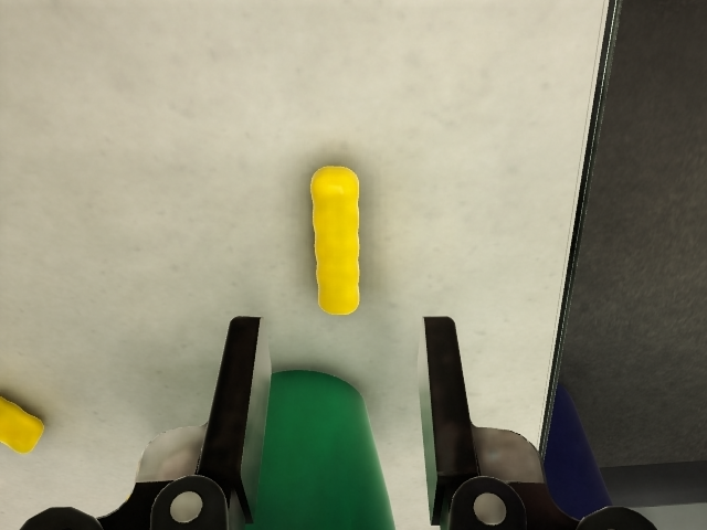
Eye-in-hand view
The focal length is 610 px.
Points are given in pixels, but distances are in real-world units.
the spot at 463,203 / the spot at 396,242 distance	0.9 inches
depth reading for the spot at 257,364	4.9 inches
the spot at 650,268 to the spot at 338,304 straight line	54.5 inches
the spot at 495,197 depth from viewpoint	6.7 inches
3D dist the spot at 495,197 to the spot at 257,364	3.3 inches
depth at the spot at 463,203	6.8 inches
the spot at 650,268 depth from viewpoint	54.6 inches
